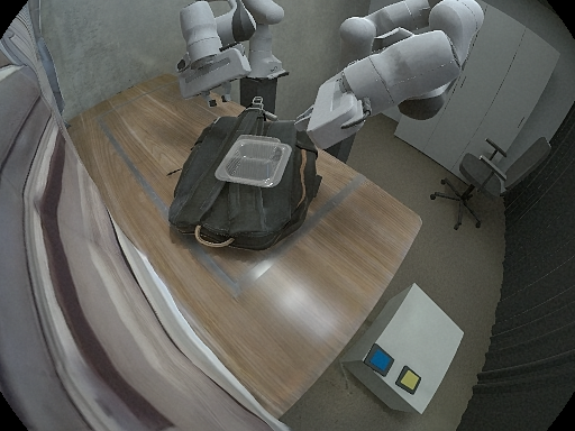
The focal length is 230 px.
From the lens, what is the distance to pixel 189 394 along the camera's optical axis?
0.575 ft

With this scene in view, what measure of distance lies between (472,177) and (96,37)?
102.78 inches

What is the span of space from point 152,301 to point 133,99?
101.6cm

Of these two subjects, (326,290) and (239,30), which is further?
(239,30)

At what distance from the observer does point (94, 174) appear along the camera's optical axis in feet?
1.781

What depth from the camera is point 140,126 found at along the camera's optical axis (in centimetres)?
70.4

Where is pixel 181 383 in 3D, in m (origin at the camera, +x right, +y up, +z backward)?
(-0.116, -0.184, -0.189)

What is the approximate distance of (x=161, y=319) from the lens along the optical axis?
31.8 centimetres

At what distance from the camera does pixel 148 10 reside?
718 mm

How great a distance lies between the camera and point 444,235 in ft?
5.422

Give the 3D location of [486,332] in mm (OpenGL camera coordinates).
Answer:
(1508, -888, -1133)

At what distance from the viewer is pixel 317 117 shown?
11.98 inches

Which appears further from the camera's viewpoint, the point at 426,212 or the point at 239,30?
the point at 426,212

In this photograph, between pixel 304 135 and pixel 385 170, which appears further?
pixel 385 170

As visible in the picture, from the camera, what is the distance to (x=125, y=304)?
0.790 ft

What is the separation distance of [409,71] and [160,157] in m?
0.653

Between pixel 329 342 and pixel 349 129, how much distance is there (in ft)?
1.134
